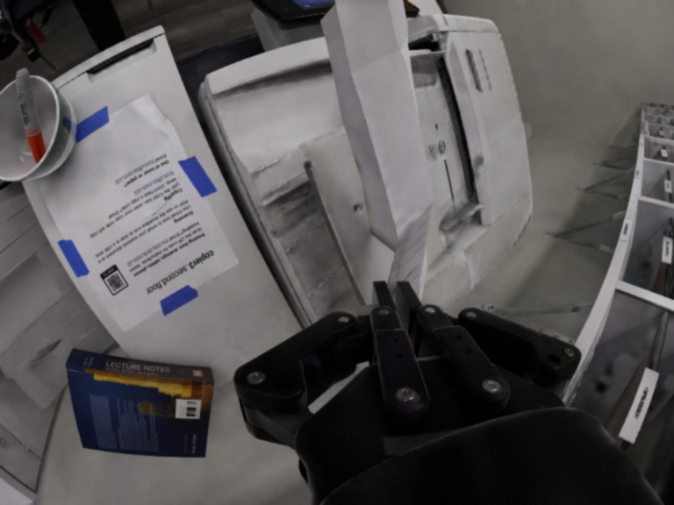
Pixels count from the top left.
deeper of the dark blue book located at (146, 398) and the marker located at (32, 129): the dark blue book
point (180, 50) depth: 0.989 m
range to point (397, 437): 0.062 m
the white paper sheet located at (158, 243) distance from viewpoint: 0.349 m
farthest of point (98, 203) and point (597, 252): point (597, 252)
